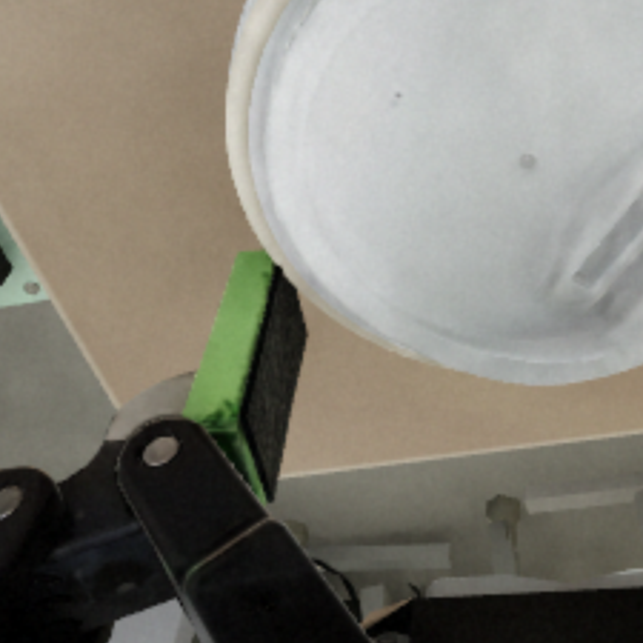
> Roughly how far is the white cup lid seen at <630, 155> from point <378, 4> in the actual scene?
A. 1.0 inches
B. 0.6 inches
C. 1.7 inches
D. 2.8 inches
C
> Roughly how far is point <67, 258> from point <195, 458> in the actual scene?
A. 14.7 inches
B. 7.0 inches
A
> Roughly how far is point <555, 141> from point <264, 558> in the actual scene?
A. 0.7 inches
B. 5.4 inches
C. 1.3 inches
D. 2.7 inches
D
